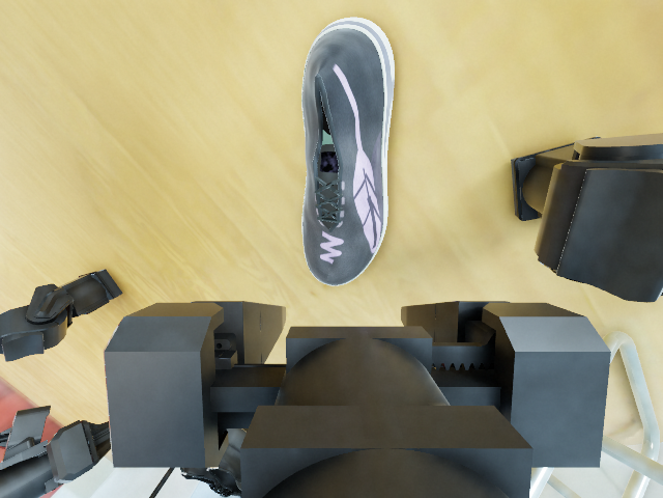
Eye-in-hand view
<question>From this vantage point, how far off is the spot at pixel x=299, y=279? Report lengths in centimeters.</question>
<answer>39.6 cm</answer>
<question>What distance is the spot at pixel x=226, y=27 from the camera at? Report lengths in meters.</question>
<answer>0.276 m</answer>
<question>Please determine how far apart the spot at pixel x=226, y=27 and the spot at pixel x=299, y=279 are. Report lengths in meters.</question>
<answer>0.323 m</answer>
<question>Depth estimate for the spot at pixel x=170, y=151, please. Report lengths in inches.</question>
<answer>14.2 in</answer>
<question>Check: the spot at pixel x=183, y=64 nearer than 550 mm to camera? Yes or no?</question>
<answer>Yes</answer>
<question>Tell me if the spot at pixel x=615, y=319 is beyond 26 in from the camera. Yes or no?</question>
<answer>No</answer>
